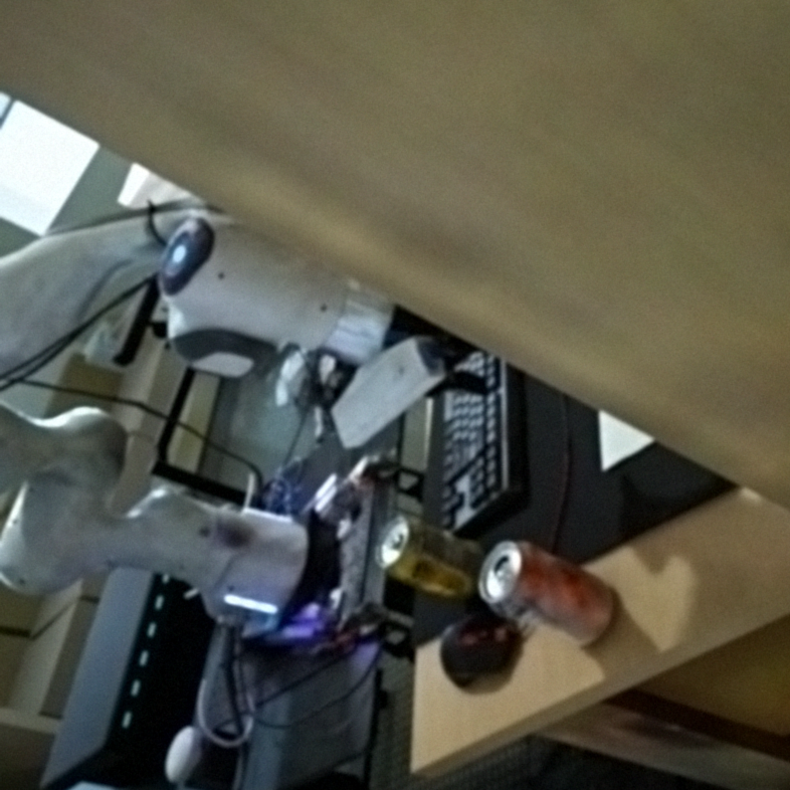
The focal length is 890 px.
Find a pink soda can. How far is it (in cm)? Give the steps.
Position in the image: (530, 580)
Opposite edges: (483, 567), (611, 615)
Span in the image = √((611 - 483)² + (615 - 567)²) = 137 px
Physical span ≈ 12.6 cm
Depth = focal length × physical span / span in the image = 890 × 12.6 / 137 = 81.9 cm
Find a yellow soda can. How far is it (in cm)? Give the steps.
Position in the image: (439, 574)
Opposite edges: (421, 587), (442, 531)
Span in the image = √((442 - 421)² + (587 - 531)²) = 60 px
Physical span ≈ 6.4 cm
Depth = focal length × physical span / span in the image = 890 × 6.4 / 60 = 94.9 cm
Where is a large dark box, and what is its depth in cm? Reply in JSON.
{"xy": [93, 712], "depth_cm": 152.4}
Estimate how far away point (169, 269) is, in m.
0.708
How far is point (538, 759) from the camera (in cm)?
190.8
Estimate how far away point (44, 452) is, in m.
1.119
